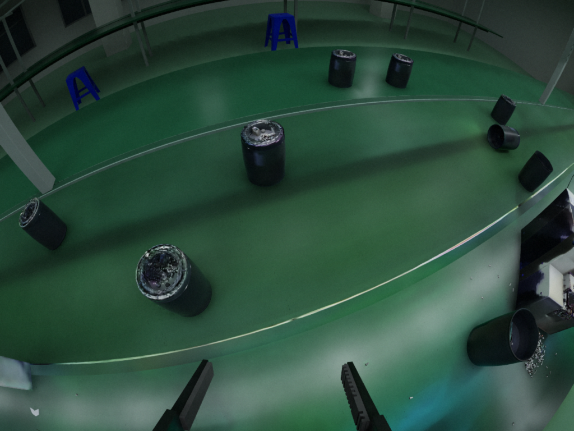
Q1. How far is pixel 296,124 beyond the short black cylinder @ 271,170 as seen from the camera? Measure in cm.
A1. 12.9

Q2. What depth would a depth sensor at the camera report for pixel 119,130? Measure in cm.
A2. 51.3

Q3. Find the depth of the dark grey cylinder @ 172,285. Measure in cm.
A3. 22.8

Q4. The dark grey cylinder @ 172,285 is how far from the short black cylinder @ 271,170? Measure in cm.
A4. 22.8

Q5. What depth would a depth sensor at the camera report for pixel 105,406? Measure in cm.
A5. 20.5

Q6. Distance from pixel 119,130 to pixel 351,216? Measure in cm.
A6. 59.6

